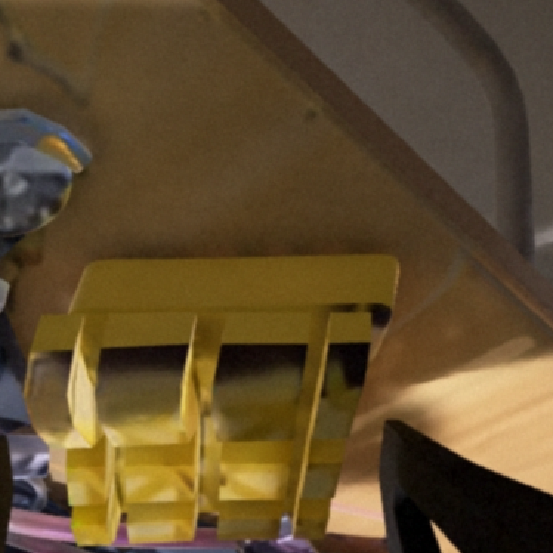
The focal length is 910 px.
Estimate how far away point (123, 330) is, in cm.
15.2
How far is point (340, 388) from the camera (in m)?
0.158
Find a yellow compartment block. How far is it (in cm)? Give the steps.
Location: (157, 380)
Edges: (25, 403), (360, 397)
Span in pixels = √((360 - 25)² + (403 - 397)²) = 335 px
Actual span ≈ 5.8 cm
Distance from the camera = focal length × actual span / span in pixels = 910 × 5.8 / 335 = 15.8 cm
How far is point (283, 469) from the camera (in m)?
0.179
